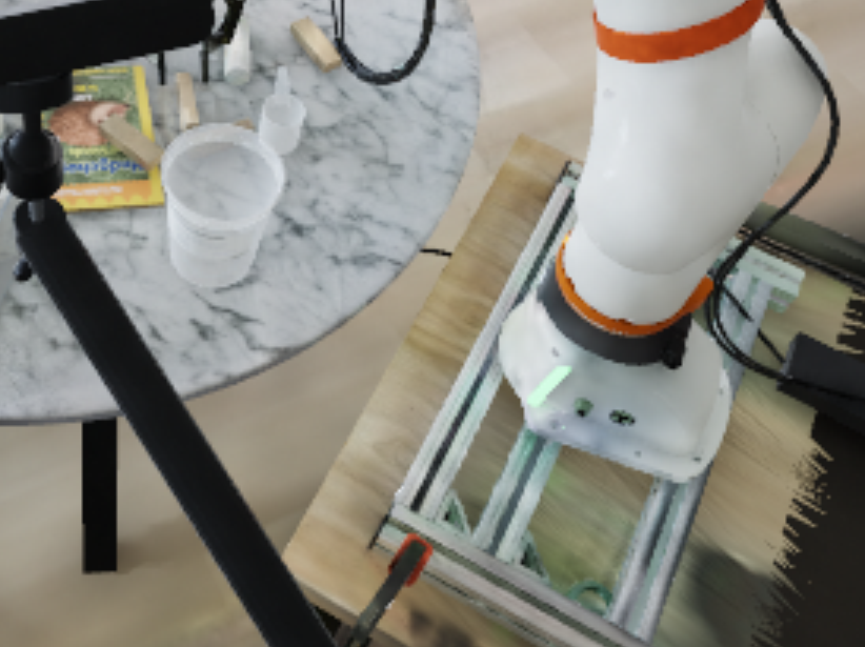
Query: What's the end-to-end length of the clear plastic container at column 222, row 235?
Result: Approx. 6.3 inches
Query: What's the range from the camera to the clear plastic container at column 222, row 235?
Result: Approx. 42.8 inches
